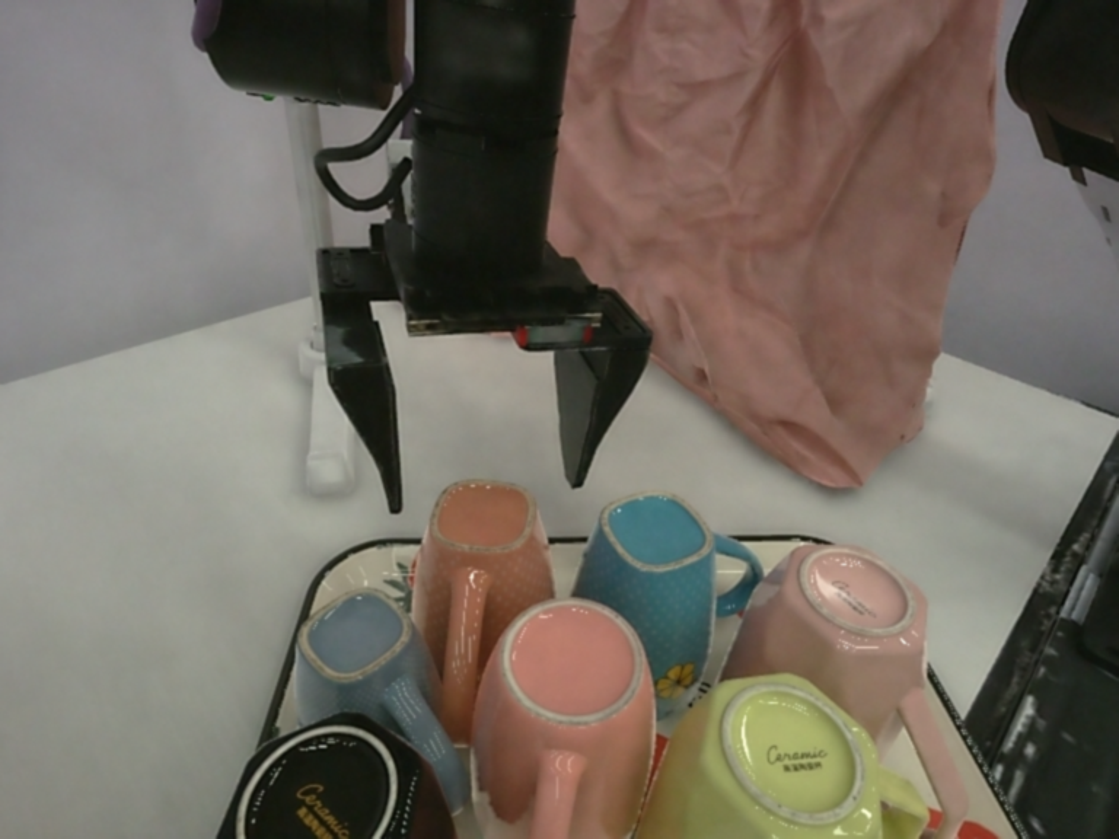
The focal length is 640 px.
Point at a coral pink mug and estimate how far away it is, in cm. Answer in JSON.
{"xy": [573, 682], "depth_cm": 24.4}
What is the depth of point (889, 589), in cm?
27.8
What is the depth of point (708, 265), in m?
0.60
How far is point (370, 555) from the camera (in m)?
0.41
